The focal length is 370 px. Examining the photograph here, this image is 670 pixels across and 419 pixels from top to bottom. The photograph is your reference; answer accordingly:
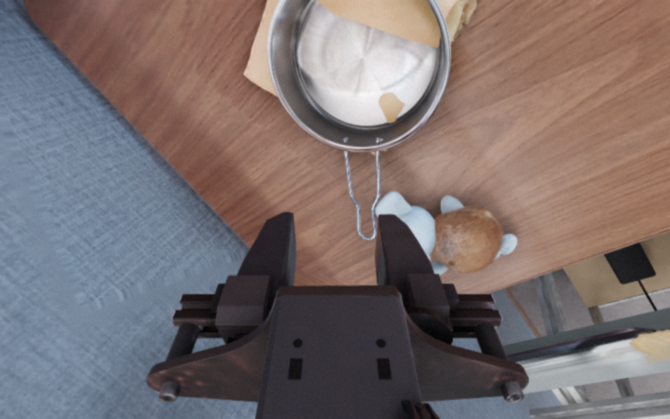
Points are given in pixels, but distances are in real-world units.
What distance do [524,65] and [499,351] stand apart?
0.165 metres

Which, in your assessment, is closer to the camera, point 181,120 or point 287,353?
point 287,353

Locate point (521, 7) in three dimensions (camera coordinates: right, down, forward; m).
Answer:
(0.096, -0.104, 0.189)

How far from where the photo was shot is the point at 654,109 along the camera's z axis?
0.644 ft

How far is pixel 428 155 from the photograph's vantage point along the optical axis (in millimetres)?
243

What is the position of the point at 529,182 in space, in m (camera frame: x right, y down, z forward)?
(0.125, -0.018, 0.234)

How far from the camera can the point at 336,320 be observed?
2.91 inches

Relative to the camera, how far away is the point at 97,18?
256 millimetres

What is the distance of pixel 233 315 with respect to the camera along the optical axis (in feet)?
0.343

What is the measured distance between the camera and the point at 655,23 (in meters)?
0.178

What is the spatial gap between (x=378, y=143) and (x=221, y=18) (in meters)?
0.129

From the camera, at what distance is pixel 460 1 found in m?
0.191

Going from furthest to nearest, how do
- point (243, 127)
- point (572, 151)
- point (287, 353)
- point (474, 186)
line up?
point (243, 127)
point (474, 186)
point (572, 151)
point (287, 353)

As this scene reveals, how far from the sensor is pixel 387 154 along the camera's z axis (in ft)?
0.820

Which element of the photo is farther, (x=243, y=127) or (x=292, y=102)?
(x=243, y=127)

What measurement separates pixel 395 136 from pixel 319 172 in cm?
7.7
